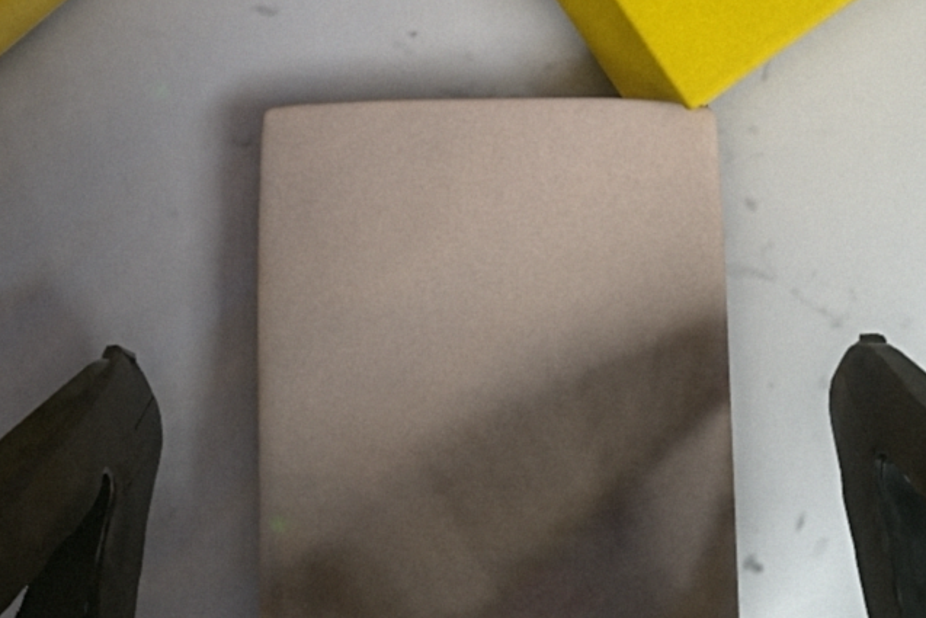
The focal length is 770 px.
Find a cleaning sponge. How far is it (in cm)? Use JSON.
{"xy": [445, 246], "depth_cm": 11.4}
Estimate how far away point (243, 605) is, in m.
0.137
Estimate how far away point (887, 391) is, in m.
0.093
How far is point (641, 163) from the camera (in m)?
0.115
